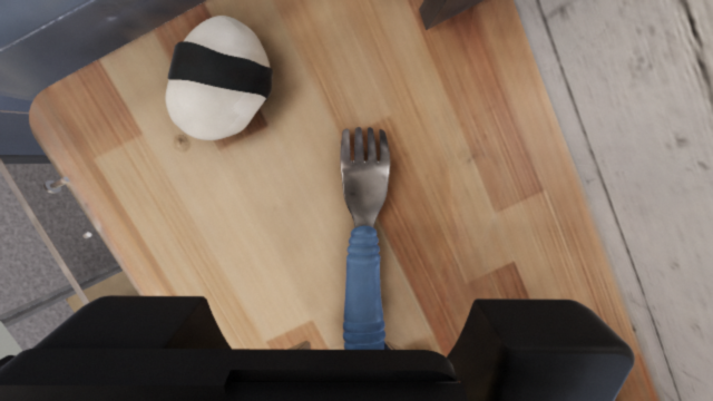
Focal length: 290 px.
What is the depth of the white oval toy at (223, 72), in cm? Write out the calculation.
Physical size ≈ 5.2 cm
Edges: (173, 122), (258, 38)
Apparent size = √((258 − 173)² + (122 − 38)²) = 120 px
Distance from the camera = focal length × physical size / apparent size = 290 × 5.2 / 120 = 12.6 cm
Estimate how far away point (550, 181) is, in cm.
15.7
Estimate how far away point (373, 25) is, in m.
0.14
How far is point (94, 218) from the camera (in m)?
0.15
